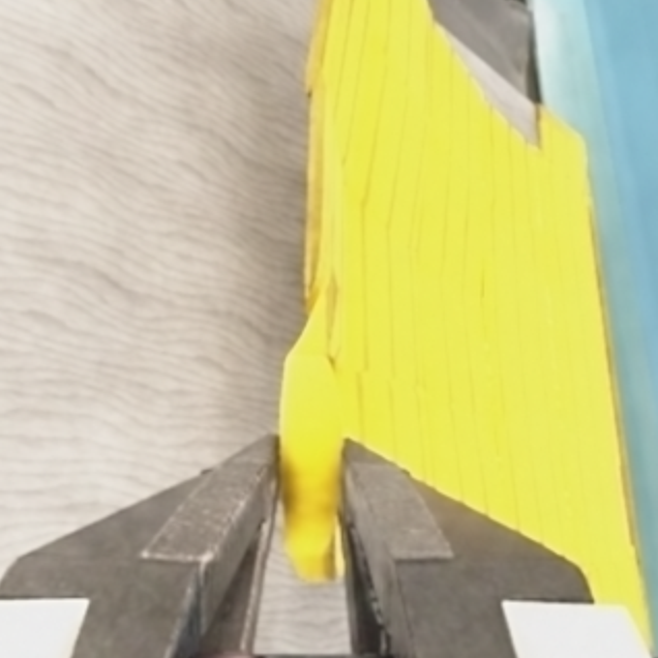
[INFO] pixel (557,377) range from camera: 45 cm
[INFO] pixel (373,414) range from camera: 27 cm
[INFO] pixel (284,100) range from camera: 33 cm
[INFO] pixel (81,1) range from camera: 26 cm
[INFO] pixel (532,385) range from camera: 42 cm
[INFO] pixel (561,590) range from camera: 8 cm
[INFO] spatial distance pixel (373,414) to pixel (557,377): 23 cm
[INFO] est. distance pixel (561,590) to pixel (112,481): 18 cm
